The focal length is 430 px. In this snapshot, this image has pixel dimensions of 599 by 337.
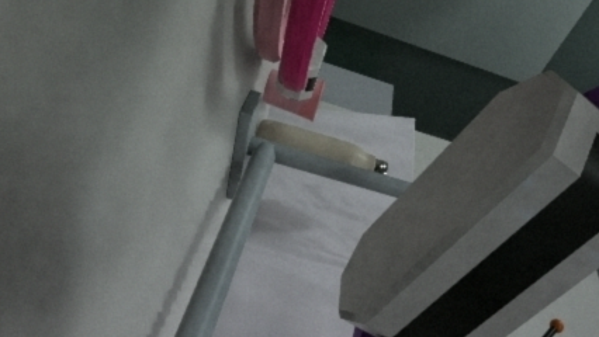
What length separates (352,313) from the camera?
123 mm

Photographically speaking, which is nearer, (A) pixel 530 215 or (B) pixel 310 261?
(A) pixel 530 215

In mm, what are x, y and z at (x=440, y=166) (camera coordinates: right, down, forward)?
(43, -1, 122)

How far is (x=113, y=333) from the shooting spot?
282 mm

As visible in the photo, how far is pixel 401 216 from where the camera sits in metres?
0.13

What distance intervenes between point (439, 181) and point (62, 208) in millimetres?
132

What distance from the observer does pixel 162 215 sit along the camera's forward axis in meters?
0.30

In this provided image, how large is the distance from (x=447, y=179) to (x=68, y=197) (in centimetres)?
13.3

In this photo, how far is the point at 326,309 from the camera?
0.66m

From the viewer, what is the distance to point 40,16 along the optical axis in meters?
0.12

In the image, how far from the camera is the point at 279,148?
0.53m

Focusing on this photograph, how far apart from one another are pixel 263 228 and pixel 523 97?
66.0 centimetres

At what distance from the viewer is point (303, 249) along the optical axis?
727 millimetres

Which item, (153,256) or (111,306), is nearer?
(111,306)

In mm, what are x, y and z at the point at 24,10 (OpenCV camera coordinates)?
(-65, -39, 116)

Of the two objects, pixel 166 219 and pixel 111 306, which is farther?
pixel 166 219

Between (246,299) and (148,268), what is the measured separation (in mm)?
363
